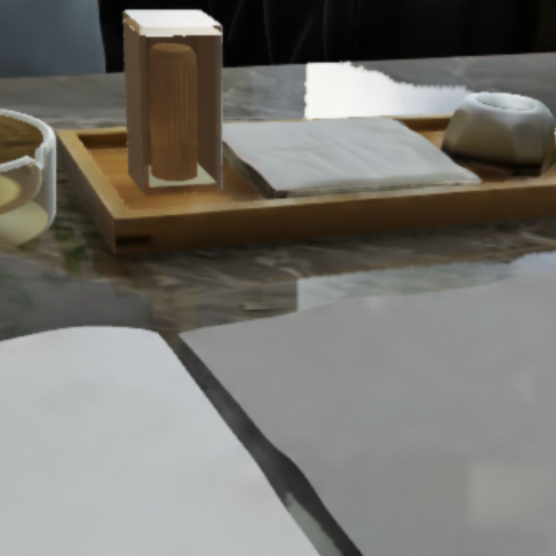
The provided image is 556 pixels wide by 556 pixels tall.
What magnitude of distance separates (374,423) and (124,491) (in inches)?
3.49

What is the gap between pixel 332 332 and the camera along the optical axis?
1.461 ft

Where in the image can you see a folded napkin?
(415, 164)

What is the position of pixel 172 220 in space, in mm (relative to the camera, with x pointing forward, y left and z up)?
(513, 47, 25)

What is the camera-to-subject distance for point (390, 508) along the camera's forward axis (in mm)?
333

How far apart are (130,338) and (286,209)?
12.6cm

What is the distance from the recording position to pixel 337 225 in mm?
543

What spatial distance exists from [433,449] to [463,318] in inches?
4.42

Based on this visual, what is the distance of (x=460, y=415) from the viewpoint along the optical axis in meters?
0.384

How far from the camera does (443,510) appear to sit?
33.3cm

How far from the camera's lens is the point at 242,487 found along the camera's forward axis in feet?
1.117

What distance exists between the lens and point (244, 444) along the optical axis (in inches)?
14.55

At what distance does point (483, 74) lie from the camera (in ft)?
2.919

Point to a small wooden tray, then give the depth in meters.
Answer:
(202,212), 0.517 meters

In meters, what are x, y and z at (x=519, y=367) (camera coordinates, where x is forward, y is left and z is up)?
(0.419, -0.093, -0.034)

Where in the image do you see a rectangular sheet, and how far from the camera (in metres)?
[406,438], 0.367 metres

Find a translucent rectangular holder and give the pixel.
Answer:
(189,84)
